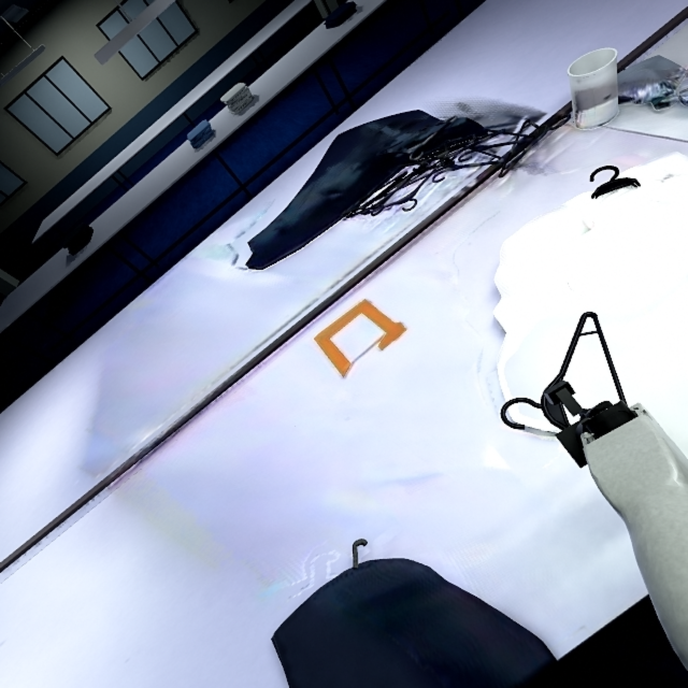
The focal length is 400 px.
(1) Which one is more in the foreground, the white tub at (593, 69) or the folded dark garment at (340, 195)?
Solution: The white tub
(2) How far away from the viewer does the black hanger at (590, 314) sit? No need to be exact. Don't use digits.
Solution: Ninety centimetres
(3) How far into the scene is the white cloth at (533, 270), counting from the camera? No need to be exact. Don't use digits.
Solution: One hundred seventeen centimetres
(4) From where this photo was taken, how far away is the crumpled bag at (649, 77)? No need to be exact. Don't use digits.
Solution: One hundred forty-two centimetres
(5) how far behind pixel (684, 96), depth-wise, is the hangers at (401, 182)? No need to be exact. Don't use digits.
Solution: Fifty-nine centimetres
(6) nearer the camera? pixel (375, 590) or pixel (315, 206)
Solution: Pixel (375, 590)
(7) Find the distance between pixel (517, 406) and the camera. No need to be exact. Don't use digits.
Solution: One hundred five centimetres
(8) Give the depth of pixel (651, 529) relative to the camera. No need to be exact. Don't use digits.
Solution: Forty centimetres
